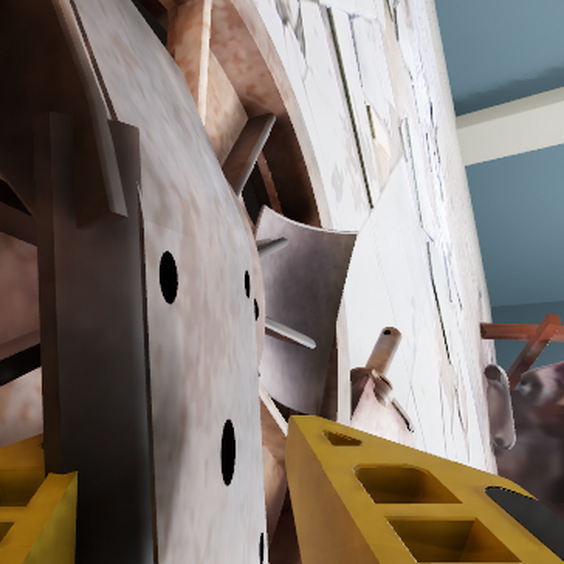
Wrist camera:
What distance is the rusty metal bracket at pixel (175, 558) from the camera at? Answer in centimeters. 8.1 centimeters
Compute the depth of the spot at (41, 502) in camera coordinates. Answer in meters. 0.057 meters
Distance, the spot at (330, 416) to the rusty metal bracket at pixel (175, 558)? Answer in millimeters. 182 millimeters
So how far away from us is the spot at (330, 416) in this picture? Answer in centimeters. 25.7 centimeters
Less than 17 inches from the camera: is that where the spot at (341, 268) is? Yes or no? Yes
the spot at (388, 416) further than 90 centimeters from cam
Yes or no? No
